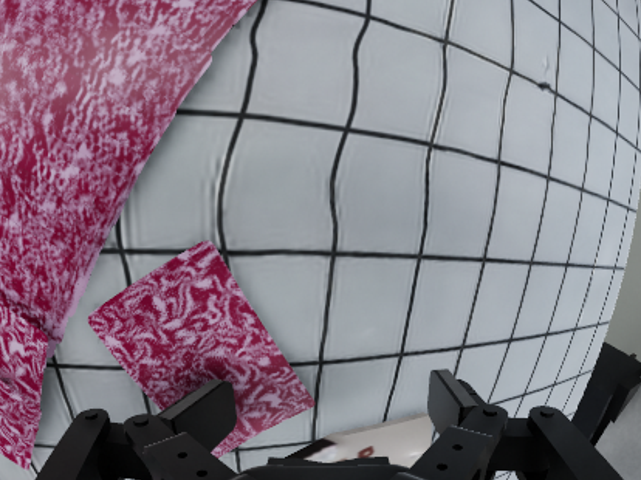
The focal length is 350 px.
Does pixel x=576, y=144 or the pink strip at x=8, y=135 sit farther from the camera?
Pixel x=576, y=144 is further away.
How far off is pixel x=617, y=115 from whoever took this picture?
170 mm, roughly.
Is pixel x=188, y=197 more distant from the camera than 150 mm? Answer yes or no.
No.
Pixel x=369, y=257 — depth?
I'd say 140 mm.
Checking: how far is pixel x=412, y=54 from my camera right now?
Estimated at 126 mm.
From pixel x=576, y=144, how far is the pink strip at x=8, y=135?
roughly 266 mm
